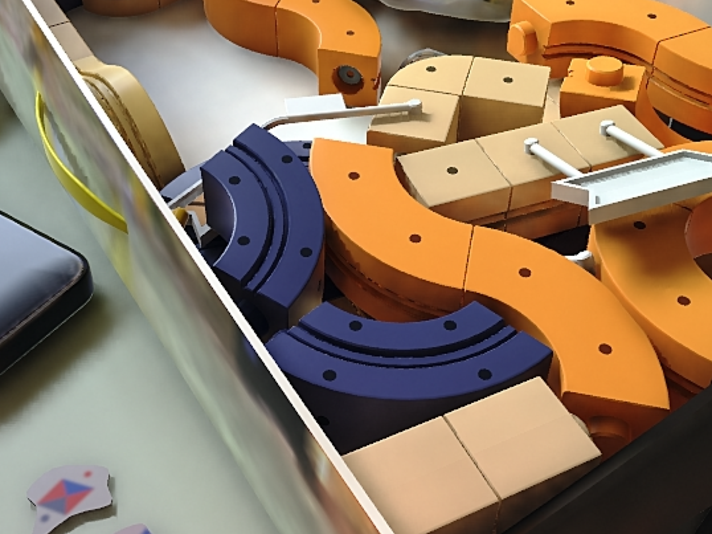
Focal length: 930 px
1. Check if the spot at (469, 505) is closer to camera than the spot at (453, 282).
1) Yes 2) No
1)
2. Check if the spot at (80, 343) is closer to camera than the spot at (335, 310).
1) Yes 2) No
2)
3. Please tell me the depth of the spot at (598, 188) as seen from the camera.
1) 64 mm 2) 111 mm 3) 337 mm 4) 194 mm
3)
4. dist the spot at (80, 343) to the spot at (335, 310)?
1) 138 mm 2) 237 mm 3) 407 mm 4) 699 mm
1)
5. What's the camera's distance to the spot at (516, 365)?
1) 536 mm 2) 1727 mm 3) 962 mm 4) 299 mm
4)
